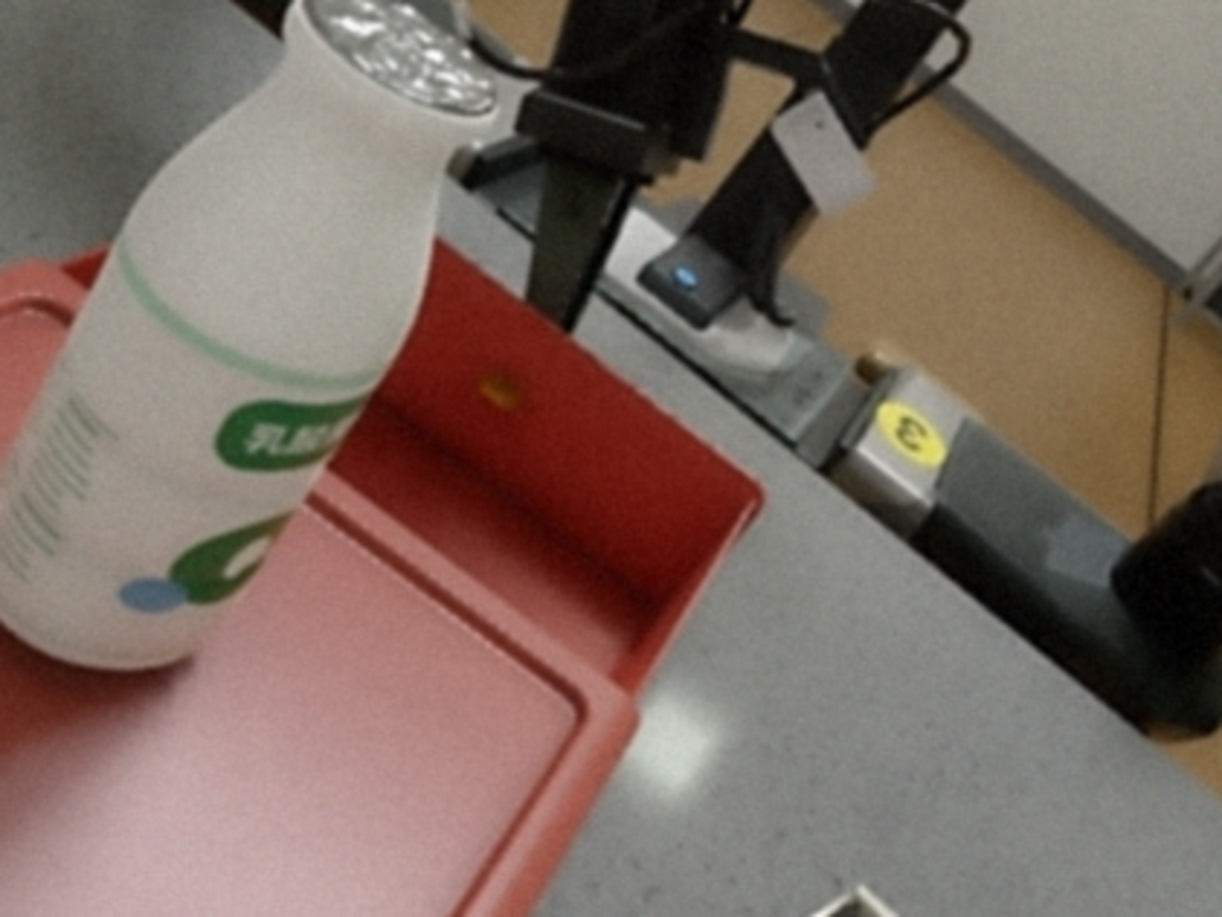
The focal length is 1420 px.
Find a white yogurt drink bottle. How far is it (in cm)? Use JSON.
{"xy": [137, 552], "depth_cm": 25.8}
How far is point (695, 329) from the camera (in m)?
0.797
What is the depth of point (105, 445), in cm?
24.9
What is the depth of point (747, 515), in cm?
48.5
